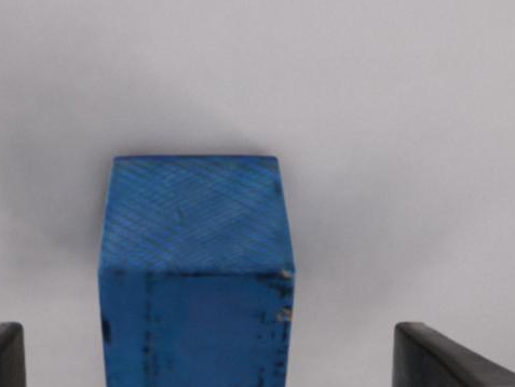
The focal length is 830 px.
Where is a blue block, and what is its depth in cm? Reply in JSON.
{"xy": [207, 315], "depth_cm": 21.0}
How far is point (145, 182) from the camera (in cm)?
23.3
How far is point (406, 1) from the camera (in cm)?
21.8
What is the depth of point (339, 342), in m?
0.287
